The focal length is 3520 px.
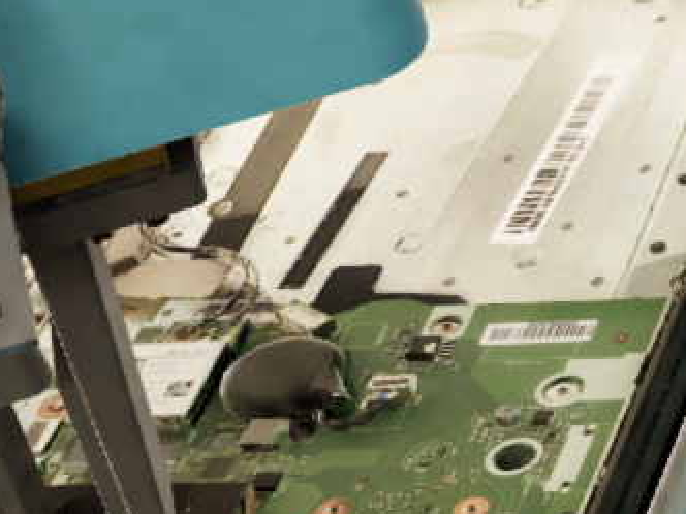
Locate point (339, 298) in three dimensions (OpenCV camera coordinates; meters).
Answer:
(-0.001, 0.007, 0.637)

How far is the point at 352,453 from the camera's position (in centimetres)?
59.1

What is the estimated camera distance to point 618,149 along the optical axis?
0.652m

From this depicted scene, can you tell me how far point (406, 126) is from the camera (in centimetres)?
68.0

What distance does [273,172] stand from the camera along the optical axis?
2.232ft

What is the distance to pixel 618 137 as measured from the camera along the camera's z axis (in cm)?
65.5

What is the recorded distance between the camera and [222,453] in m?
0.602

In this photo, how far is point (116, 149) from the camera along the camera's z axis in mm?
468

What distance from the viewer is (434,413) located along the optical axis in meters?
0.594

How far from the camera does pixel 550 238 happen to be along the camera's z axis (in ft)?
2.081
